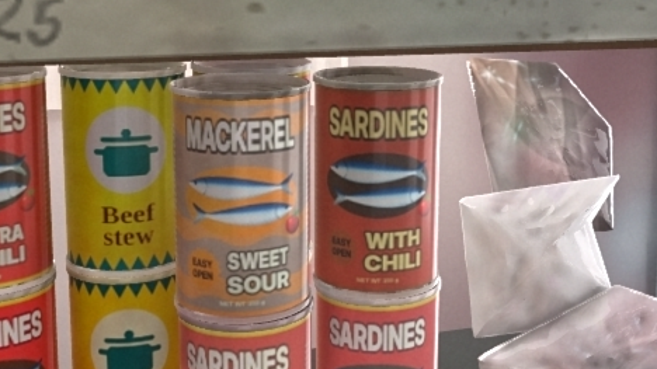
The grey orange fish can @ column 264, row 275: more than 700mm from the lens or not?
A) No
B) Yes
A) No
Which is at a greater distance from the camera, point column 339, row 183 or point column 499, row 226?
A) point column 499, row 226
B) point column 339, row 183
A) point column 499, row 226
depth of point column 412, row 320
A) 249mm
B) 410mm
B) 410mm
